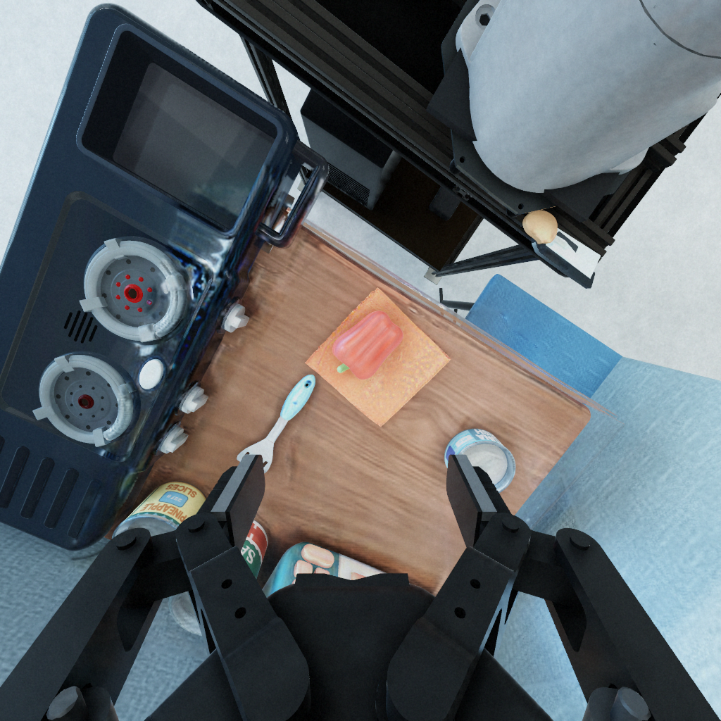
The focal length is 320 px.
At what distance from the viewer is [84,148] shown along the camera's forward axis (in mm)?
249

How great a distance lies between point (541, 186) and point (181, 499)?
455mm

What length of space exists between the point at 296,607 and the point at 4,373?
1.211 feet

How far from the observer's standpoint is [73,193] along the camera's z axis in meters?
0.26

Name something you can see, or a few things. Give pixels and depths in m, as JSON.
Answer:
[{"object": "toy slotted spatula", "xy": [262, 447], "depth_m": 0.340}, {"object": "white stove button", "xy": [147, 375], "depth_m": 0.288}, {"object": "red bell pepper", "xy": [372, 346], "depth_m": 0.289}, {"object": "black toy stove", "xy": [158, 231], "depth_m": 0.265}]

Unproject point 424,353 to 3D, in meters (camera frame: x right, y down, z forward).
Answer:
(0.067, -0.008, 0.334)

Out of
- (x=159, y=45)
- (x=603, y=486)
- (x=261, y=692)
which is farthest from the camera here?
(x=603, y=486)

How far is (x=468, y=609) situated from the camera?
7.4cm

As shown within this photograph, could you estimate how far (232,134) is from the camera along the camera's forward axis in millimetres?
275

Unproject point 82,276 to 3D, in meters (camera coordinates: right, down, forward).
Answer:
(-0.236, -0.071, 0.272)

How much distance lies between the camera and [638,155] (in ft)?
0.89

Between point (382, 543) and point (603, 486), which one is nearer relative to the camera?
point (382, 543)

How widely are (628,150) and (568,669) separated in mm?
573

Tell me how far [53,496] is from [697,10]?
544mm

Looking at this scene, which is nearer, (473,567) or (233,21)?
(473,567)

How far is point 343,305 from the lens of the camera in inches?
12.74

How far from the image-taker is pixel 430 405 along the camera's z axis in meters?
0.35

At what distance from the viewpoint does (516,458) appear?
1.199 feet
